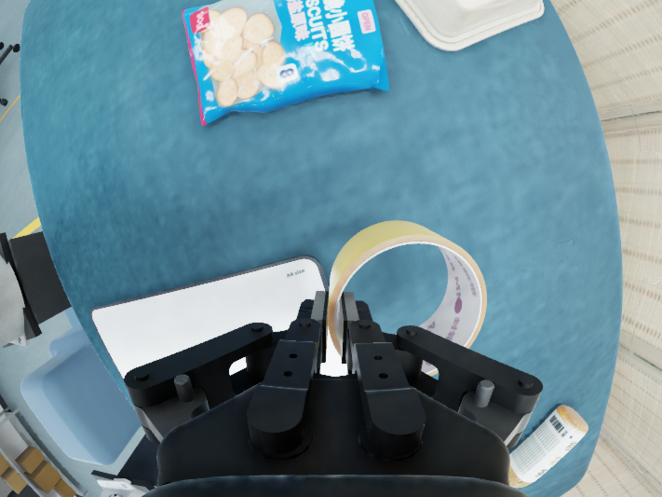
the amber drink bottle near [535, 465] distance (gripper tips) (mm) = 408
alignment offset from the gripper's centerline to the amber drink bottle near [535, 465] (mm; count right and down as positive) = [278, 295]
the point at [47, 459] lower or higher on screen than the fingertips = lower
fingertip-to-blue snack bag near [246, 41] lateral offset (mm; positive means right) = -70
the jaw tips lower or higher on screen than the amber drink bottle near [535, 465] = higher
